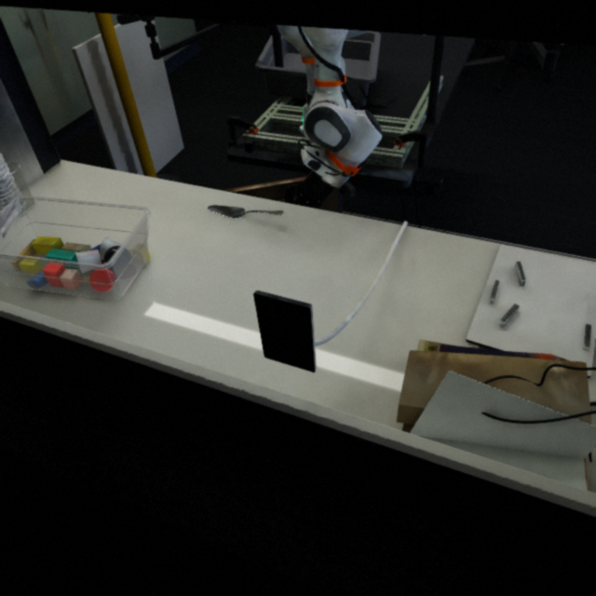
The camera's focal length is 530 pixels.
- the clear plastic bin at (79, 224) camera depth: 1.18 metres
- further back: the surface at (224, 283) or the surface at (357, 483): The surface at (224, 283)
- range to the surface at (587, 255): 2.37 metres
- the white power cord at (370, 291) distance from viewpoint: 0.91 metres
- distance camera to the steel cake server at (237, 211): 1.28 metres
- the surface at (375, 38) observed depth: 1.94 metres
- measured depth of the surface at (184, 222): 1.27 metres
